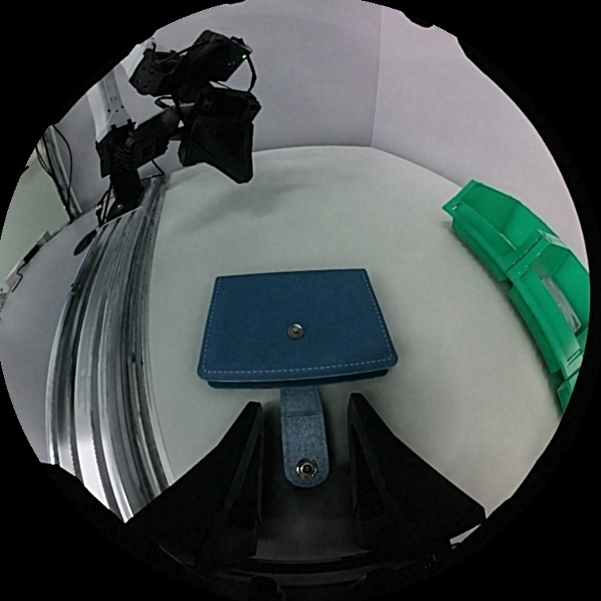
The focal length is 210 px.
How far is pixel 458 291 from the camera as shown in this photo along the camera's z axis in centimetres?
15.6

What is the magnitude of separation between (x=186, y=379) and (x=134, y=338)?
2.81 inches

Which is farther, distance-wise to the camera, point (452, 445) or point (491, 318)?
point (491, 318)

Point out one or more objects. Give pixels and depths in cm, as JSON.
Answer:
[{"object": "green bin", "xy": [473, 224], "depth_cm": 17.6}, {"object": "blue card holder", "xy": [242, 333], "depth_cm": 10.9}]

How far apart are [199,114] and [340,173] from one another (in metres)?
0.280

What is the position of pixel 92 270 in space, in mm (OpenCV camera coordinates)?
(-240, -35, 158)

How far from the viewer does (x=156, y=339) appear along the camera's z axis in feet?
0.409

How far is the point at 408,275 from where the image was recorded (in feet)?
0.547

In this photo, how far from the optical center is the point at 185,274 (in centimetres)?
16.6

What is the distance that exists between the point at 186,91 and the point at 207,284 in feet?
0.805

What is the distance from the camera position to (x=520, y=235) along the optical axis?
196 millimetres

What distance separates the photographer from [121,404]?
0.098m

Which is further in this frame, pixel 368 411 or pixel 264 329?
pixel 264 329

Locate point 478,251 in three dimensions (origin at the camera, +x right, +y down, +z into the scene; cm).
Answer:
(21.5, -5.9, 18.7)

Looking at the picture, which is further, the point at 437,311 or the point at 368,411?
the point at 437,311

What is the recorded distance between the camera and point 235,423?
2.78 inches

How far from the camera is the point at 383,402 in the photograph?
102 millimetres

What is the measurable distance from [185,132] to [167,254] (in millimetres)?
142
